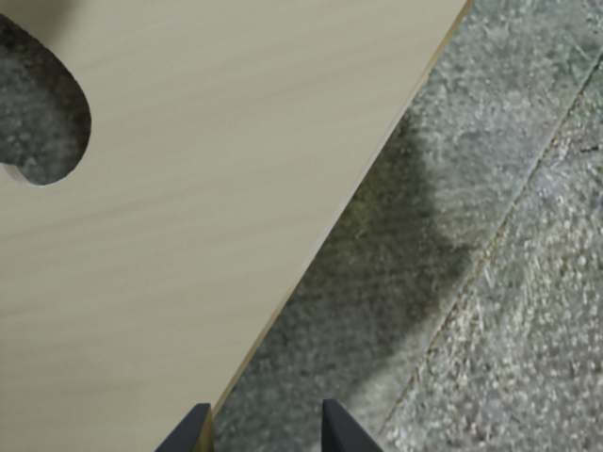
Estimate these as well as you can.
Operator: To aim straight at the point at (597, 104), how far up or down in the gripper frame should the gripper travel, in cm?
Robot: 1.7 centimetres up.
Operator: need to line the fingers up with the point at (597, 104), which way, left or right?
(A) left
(B) right
Robot: (B)
Operator: How far to go forward till I'm level with the point at (597, 104)?
(A) 15.2 centimetres
(B) 33.5 centimetres
(C) 10.3 centimetres
(D) 22.6 centimetres
Robot: (B)
Operator: Relative to the TCP, is the point at (345, 392) off to the right?
(A) Yes
(B) No
Robot: (A)
Operator: How far should you strafe to line up with the point at (172, 331)?
(A) 5.3 centimetres left
(B) 5.3 centimetres right
Robot: (A)
